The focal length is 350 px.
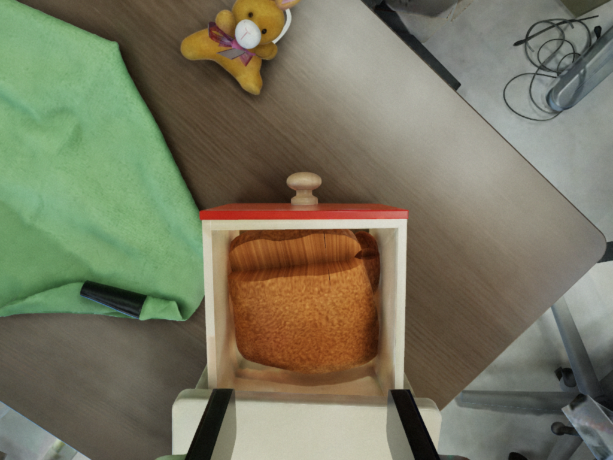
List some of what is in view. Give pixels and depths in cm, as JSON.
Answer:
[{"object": "orange bunny doll", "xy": [251, 29], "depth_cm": 21.4}]

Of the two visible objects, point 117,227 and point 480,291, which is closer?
point 117,227

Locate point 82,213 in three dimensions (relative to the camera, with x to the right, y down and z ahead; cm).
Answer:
(-17.1, -1.3, 27.0)

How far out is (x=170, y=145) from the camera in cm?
27.1

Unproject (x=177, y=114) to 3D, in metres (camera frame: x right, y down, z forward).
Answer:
(-0.097, -0.087, 0.266)

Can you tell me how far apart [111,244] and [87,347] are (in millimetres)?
98

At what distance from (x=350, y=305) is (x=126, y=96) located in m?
0.21

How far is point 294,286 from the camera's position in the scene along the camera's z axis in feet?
0.73

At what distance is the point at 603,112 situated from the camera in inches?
36.59

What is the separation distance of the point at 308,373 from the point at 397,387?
64mm

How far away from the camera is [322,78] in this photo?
0.857ft

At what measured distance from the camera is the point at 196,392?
7.72 inches

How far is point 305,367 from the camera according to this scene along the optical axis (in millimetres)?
236

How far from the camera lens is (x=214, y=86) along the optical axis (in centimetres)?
26.2

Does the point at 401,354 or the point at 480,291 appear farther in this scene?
the point at 480,291

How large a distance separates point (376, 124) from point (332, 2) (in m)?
0.09

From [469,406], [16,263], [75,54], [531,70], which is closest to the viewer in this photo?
[75,54]

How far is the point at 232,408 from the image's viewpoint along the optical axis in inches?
4.93
